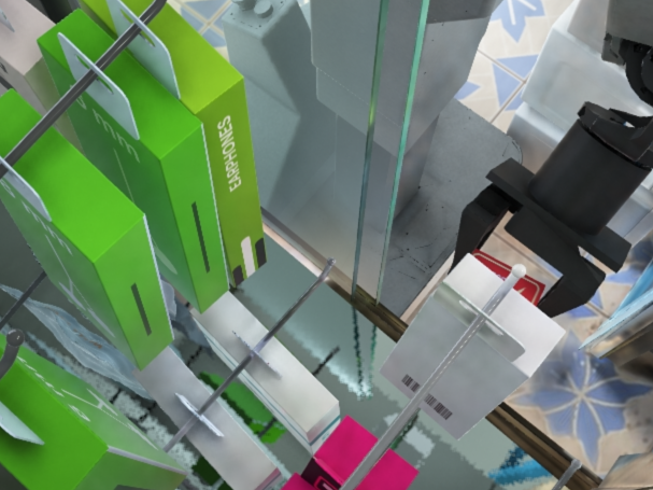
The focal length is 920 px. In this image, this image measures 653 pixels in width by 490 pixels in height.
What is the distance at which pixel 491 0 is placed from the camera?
831 millimetres

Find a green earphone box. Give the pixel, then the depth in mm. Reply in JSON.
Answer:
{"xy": [90, 234], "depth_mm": 354}

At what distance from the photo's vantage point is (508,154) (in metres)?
1.803

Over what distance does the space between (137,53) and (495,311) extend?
0.201 m

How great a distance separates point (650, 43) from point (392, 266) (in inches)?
47.75

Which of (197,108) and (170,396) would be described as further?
(170,396)

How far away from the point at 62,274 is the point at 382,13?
0.214 m

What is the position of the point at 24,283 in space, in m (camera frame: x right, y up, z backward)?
(-0.270, -0.035, -0.811)

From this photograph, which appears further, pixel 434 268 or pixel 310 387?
pixel 434 268

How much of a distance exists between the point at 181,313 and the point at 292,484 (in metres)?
0.215

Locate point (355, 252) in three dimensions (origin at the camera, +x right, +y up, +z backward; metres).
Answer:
(0.021, -0.005, -0.676)

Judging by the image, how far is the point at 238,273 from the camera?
21.61 inches

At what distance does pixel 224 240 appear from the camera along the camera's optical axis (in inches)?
19.52

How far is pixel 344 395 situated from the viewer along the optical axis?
778 mm

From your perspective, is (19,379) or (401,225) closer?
(19,379)

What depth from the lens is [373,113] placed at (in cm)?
45.9

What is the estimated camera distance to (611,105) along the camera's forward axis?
1.559 metres

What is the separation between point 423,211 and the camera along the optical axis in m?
1.769
